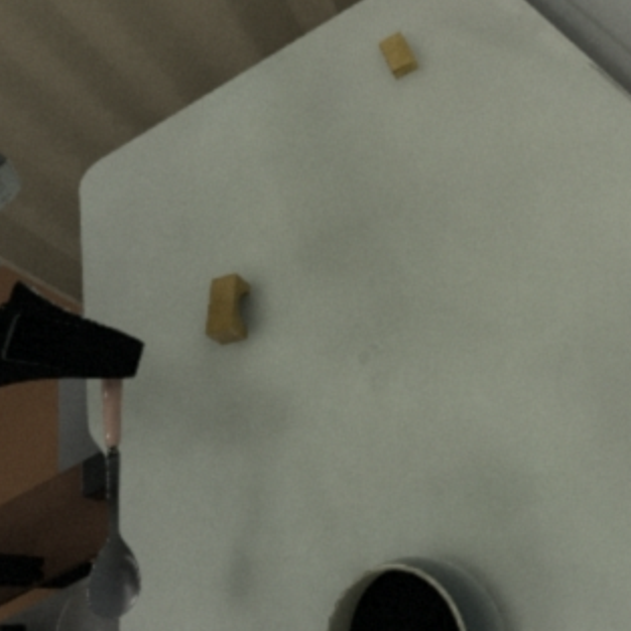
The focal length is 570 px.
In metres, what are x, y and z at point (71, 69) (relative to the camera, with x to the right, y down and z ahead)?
(-0.353, -0.368, 0.839)

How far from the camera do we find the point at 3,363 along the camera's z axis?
294mm

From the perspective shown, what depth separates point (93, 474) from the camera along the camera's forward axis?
2.792 feet

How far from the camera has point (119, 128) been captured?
93.4 centimetres

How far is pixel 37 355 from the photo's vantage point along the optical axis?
0.31 m

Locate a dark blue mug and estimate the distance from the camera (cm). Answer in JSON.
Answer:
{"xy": [426, 611], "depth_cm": 33.3}

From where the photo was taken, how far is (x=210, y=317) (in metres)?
0.53

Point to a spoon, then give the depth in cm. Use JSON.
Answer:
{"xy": [119, 579], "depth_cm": 34.4}

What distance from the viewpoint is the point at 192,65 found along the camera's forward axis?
2.928ft

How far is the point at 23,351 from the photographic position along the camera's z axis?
312 mm

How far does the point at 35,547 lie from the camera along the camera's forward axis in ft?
2.93
